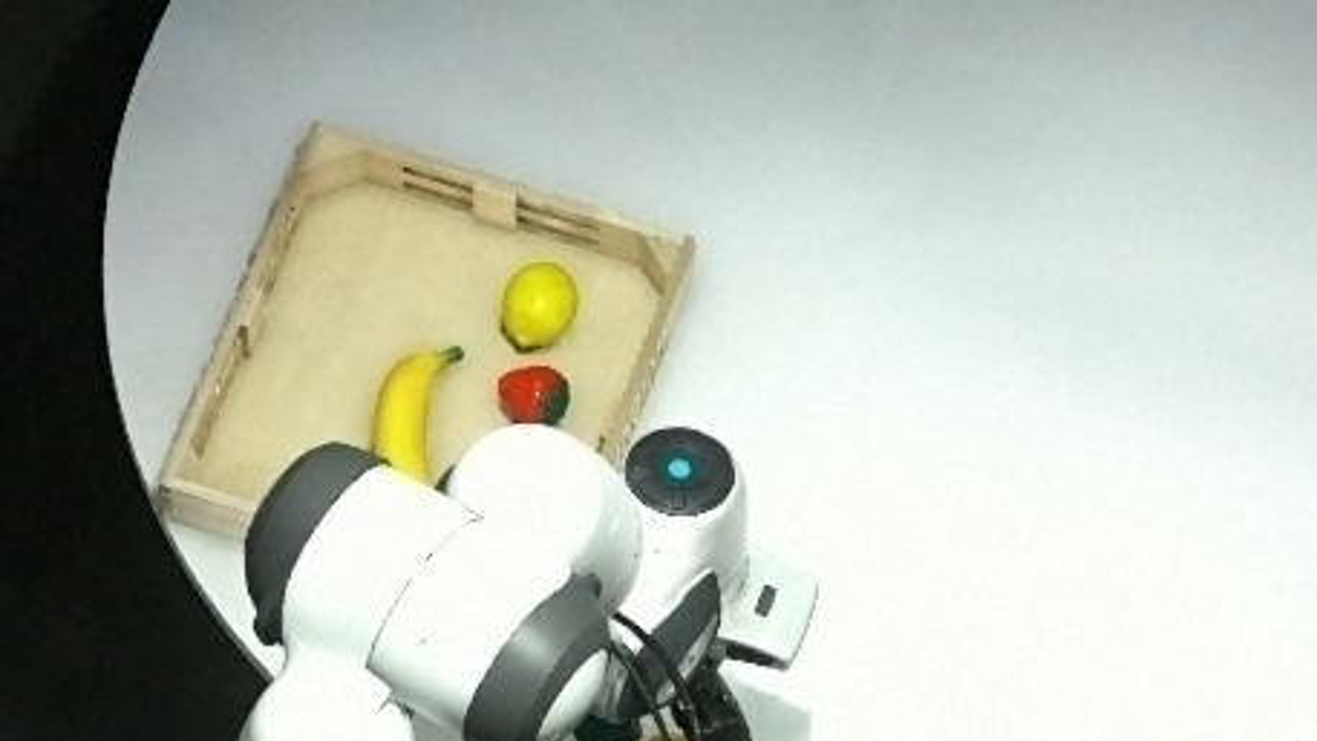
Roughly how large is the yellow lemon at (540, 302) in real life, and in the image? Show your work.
True span ≈ 5.6 cm
Opposite edges: (540, 263), (540, 345)
Apparent span = 345 - 263 = 82 px
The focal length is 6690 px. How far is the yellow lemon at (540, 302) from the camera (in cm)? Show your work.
Depth = focal length × true span / apparent span = 6690 × 5.6 / 82 = 456.9 cm
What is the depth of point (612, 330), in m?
4.632
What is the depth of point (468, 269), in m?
4.647
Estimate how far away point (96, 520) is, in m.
5.387
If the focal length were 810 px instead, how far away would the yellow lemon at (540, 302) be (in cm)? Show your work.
Depth = focal length × true span / apparent span = 810 × 5.6 / 82 = 55.3 cm
